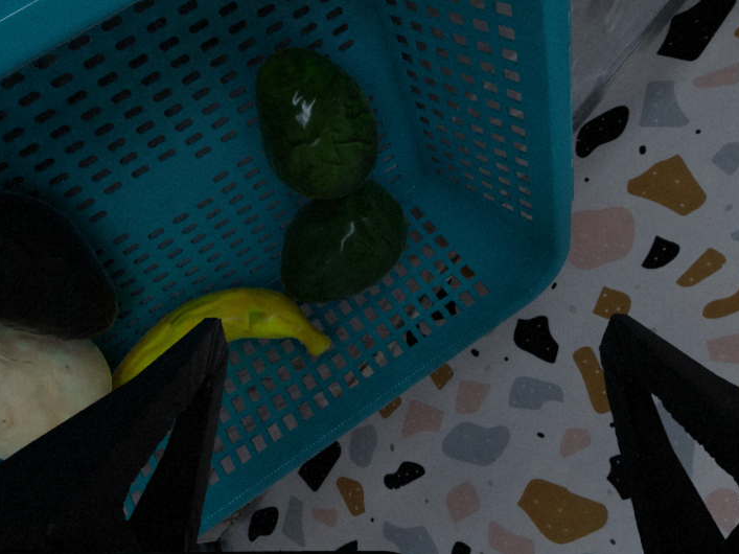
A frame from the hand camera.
Operator: Please report the distance between the lens and the dark green round fruit located at (329,266).
Robot: The depth is 31.3 cm.
Operator: Taking depth into account, what's the distance between the dark green round fruit located at (329,266) and the blue plastic basket located at (483,243)?
Robot: approx 10.2 cm
Operator: the dark avocado located at (43,264) vs the blue plastic basket located at (483,243), which is further away
Robot: Farther: the blue plastic basket
Operator: Find out if the surface at (642,45) is farther than 90 cm from the camera
Return a boolean.
Robot: False
Operator: depth of the surface at (697,183) relative to the surface at (159,316), how much more
Robot: Estimated 5.9 cm.
Operator: The surface at (600,527) or the surface at (164,18): which one is nearer the camera?
Robot: The closer one is the surface at (164,18).
Operator: Can you measure the surface at (159,316) to the dark avocado located at (43,264)?
Robot: It's about 11.4 cm.
Operator: Tell me how far it is between the surface at (600,527) and the surface at (164,18).
Robot: approx 40.7 cm
